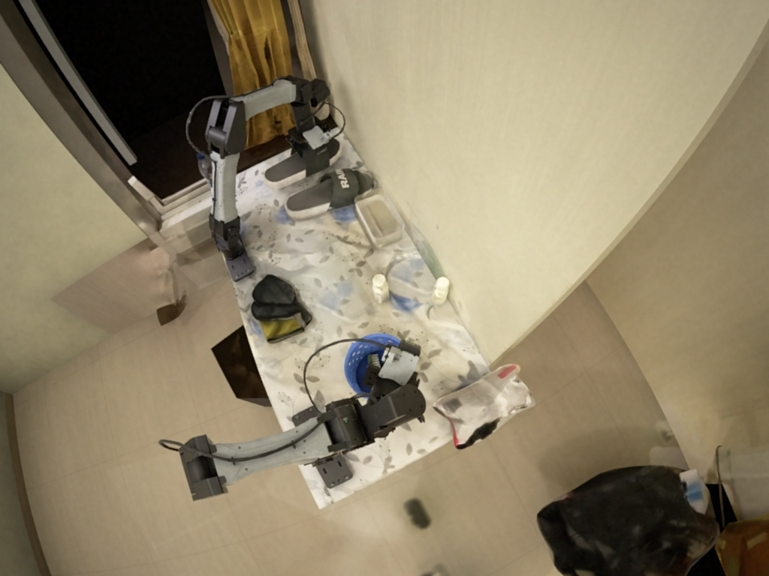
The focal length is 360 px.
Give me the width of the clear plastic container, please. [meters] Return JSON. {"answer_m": 0.103}
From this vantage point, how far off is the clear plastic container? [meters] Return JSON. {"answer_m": 1.037}
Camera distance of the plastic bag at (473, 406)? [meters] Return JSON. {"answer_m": 0.769}
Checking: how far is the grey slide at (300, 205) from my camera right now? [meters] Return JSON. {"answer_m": 1.065}
